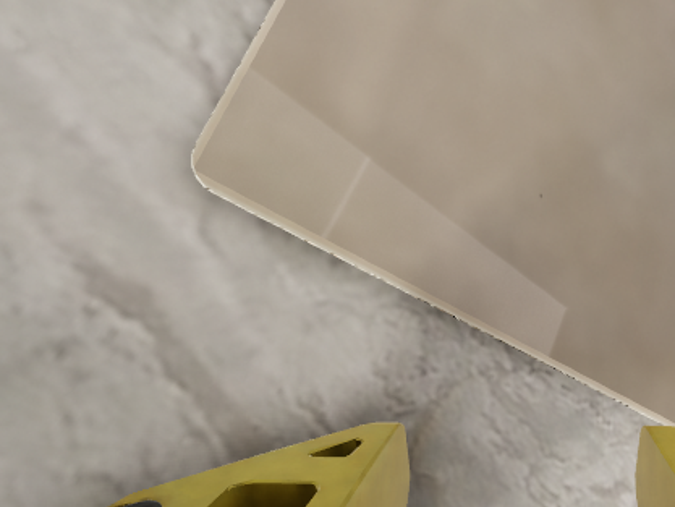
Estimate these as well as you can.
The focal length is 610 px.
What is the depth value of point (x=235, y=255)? roughly 3.9 inches
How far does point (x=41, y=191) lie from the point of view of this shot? roughly 3.6 inches
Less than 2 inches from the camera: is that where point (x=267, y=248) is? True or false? false
